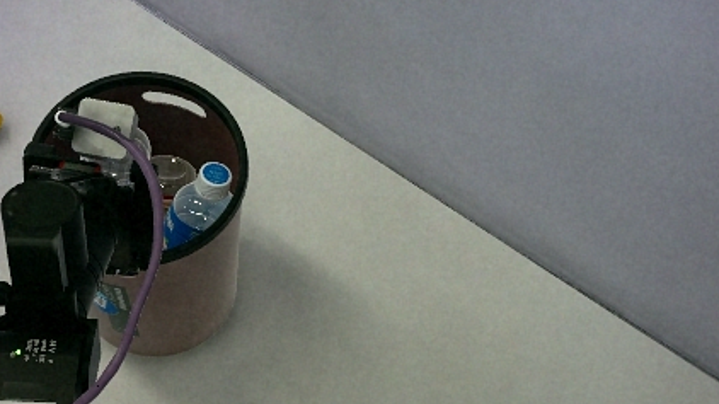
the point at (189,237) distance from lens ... 5ft
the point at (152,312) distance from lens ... 5ft
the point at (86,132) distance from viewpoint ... 4ft
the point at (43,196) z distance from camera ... 4ft
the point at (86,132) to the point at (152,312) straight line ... 1ft
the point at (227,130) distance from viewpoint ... 5ft
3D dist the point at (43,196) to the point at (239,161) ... 1ft
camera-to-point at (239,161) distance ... 5ft
